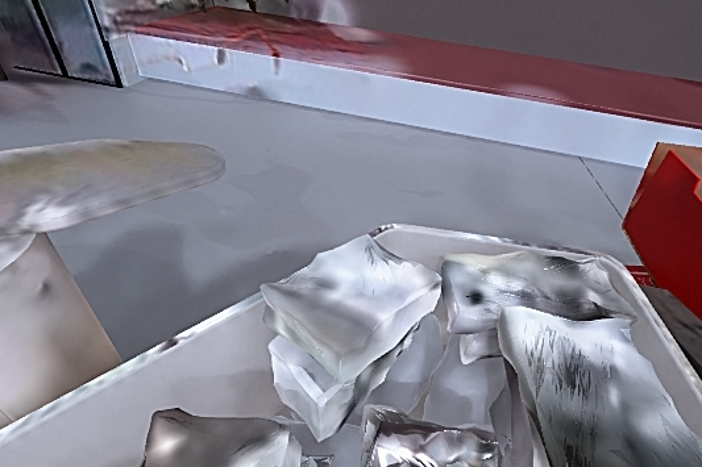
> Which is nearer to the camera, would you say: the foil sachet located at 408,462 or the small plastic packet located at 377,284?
Looks like the foil sachet.
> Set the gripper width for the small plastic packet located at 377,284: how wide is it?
The small plastic packet located at 377,284: about 2.0 in.
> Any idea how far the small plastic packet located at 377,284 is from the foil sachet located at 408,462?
2.4 in
